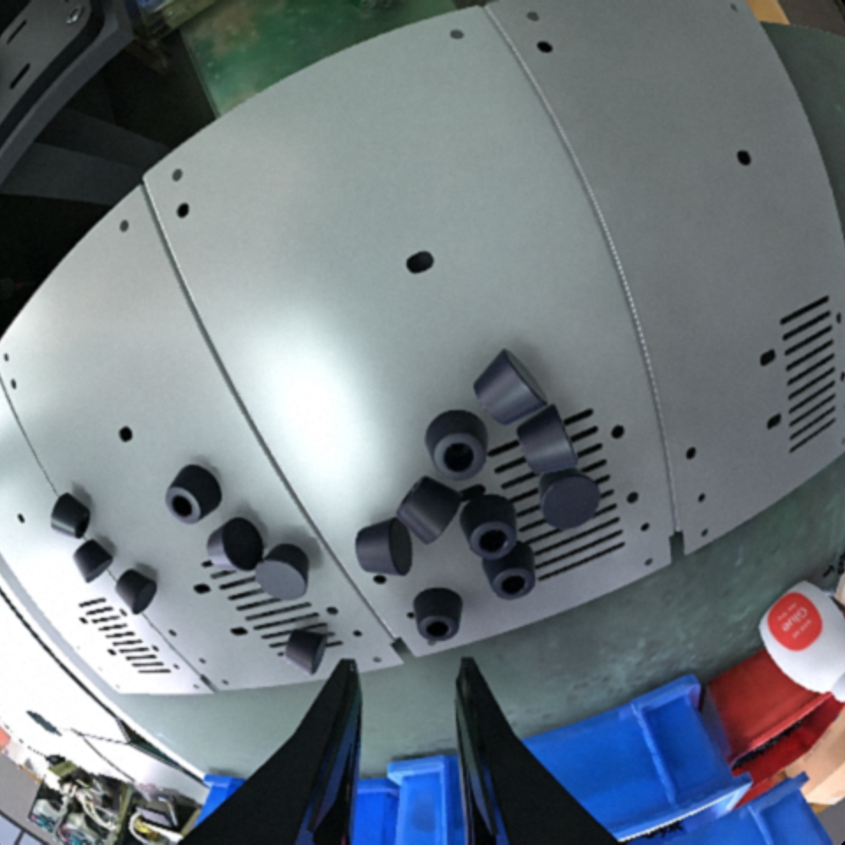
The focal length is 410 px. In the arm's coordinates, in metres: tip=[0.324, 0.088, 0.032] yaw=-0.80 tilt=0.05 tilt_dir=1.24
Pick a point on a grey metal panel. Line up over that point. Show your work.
Grey metal panel: at (125, 345)
Going straight down, the gripper lands at: (414, 593)
Offset right in the image ≈ -0.095 m
Offset up in the image ≈ 0.091 m
Image right, in the arm's axes = (cos(yaw), sin(yaw)) = (cos(-0.80), sin(-0.80)) = (0.697, -0.717)
Image up, in the arm's axes = (-sin(yaw), cos(yaw)) = (0.717, 0.697)
Move = offset right × image right + offset up × image up = -0.095 × (0.697, -0.717) + 0.091 × (0.717, 0.697) = (-0.001, 0.132) m
New position = tip + move = (0.324, 0.088) + (-0.001, 0.132) = (0.323, 0.220) m
Length of the move = √((-0.001)² + 0.132²) = 0.132 m
Already lined up (within 0.02 m)? 0.132 ≥ 0.02, so no
